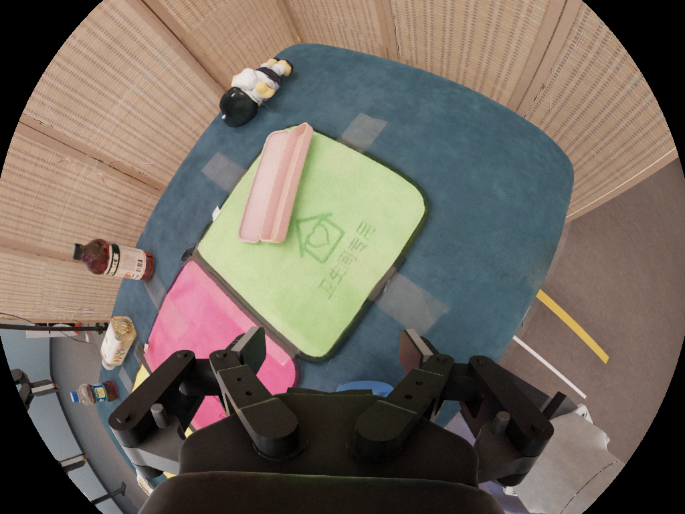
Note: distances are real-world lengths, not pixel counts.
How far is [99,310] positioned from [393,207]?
5.361 ft

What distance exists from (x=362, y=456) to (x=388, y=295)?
26.7 cm

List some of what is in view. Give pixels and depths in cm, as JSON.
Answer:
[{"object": "dark brown bottle", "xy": [98, 258], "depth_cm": 27.0}, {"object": "yellow cloth", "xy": [142, 376], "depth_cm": 37.2}, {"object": "pink case", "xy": [275, 154], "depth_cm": 36.9}, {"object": "dark drink bottle", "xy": [107, 391], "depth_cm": 35.9}, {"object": "clear tape", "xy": [413, 303], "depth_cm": 29.9}]

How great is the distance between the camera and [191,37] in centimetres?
42.0

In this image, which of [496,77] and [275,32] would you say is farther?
[275,32]

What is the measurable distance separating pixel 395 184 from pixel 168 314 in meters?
0.462

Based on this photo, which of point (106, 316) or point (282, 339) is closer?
point (282, 339)

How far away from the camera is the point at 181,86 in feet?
1.750

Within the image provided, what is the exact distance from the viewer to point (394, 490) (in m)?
0.019

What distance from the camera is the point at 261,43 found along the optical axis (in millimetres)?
672

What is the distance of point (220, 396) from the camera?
0.089m

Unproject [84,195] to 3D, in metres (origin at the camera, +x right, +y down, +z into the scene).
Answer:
(-0.979, -0.232, 0.519)

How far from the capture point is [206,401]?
0.329m

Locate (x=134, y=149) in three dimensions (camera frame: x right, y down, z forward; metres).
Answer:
(-0.762, -0.392, 0.590)

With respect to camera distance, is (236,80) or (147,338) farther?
(147,338)

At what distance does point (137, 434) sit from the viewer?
39 millimetres

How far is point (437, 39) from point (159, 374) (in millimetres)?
932

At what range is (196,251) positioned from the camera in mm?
380
